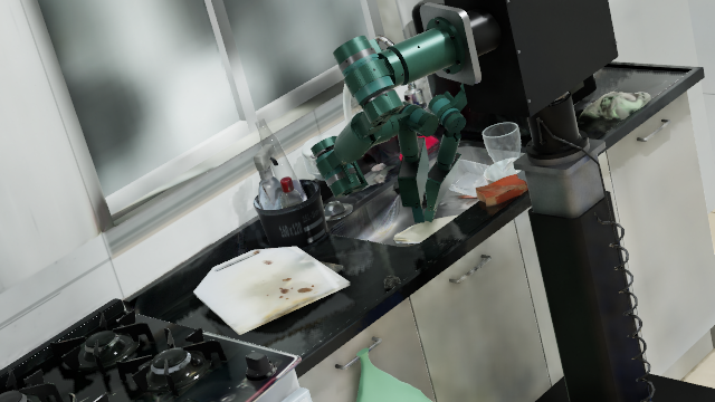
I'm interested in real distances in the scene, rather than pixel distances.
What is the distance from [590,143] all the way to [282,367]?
832 millimetres

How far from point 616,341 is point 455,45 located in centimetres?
84.6

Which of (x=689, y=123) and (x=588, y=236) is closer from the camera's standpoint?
(x=588, y=236)

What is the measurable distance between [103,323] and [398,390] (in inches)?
26.35

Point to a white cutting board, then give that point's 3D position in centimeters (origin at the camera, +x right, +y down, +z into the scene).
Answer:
[263,285], at (-21.6, 19.3, 342.0)

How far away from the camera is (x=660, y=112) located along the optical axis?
4.01 m

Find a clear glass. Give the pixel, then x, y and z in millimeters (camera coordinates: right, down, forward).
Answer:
[503,153], at (368, -120, 3777)

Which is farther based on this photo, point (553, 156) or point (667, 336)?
point (667, 336)

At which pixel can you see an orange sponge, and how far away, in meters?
[508,188], 3.594 meters

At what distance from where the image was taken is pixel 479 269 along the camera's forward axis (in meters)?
3.54

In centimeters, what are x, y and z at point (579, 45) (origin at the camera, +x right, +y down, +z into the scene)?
(46.0, -32.4, 310.5)

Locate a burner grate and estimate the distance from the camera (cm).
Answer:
(134, 371), 310.0 cm

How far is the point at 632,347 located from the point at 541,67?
0.75m

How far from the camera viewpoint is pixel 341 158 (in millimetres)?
3077

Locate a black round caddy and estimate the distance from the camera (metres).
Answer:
(306,230), 3.609 metres

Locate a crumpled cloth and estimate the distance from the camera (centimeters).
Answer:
[613,101], 385.9 centimeters

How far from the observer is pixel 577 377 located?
11.209 ft

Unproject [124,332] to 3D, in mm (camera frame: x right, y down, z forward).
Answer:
(-506, 285, 3251)

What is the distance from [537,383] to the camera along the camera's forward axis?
3758 mm

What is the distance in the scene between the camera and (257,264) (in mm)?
3533

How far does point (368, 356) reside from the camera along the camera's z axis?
3.26m

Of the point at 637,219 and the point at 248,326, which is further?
the point at 637,219

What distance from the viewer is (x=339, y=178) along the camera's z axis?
3151mm
